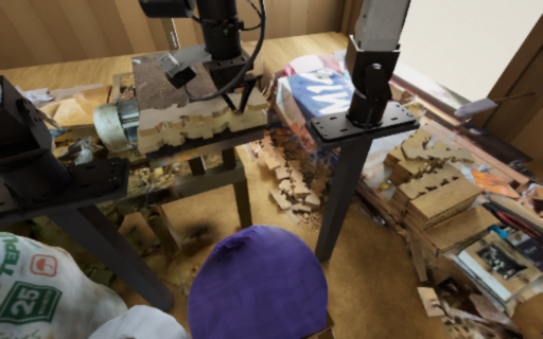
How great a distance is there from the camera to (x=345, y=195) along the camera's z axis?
623mm

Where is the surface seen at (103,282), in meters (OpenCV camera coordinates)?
(-0.543, 0.365, 0.804)

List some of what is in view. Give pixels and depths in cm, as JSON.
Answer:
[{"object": "square wooden box", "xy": [504, 292], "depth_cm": 62.2}, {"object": "notched wooden strip", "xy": [445, 170], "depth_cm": 82.4}, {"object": "orange card", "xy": [493, 186], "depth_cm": 88.2}]

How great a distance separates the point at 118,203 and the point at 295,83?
1.11 metres

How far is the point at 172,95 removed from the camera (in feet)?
1.90

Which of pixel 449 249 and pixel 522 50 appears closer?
pixel 449 249

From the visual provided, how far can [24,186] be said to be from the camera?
33.1 centimetres

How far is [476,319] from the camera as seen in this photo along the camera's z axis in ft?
2.46

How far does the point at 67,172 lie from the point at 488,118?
1911 mm

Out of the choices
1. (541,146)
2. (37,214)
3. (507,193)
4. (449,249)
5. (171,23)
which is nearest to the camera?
(37,214)

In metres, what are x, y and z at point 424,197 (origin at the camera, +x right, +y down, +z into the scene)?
(0.459, 0.084, 0.746)

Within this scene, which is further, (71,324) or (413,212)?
(413,212)

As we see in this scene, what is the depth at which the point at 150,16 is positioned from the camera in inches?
13.91

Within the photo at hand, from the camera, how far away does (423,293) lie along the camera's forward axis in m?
0.80

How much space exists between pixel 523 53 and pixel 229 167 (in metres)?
1.55

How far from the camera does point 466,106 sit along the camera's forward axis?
1162mm

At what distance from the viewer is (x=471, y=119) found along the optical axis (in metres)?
1.53

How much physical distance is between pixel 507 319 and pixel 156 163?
1019mm
